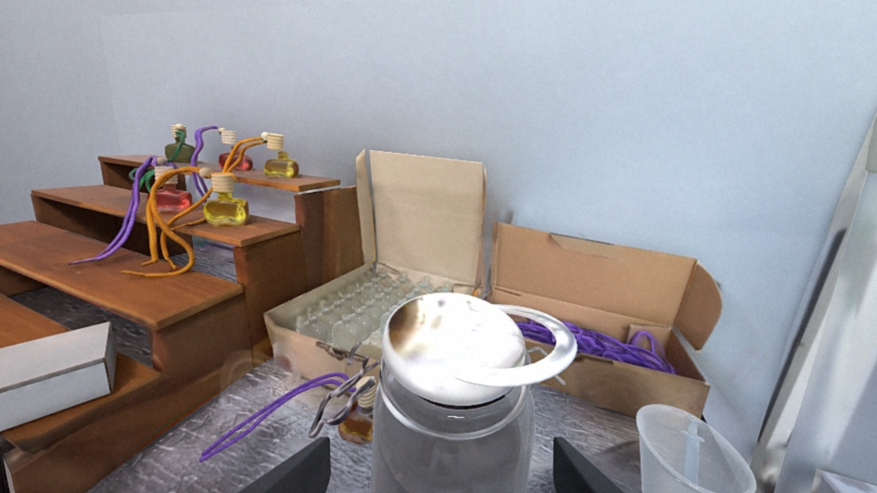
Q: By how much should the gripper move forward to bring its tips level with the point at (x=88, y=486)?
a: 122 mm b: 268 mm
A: a: 122 mm
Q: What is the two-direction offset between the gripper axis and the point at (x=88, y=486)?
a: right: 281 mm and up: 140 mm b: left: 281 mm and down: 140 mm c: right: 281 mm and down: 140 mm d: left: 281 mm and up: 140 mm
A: b: left: 281 mm and down: 140 mm
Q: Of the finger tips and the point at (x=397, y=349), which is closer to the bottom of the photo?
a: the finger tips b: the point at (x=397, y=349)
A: a: the finger tips
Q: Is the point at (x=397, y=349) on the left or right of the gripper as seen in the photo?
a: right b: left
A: b: left
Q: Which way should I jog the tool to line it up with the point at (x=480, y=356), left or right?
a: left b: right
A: b: right
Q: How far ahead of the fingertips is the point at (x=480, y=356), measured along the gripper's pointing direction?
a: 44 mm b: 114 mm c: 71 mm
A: c: 71 mm
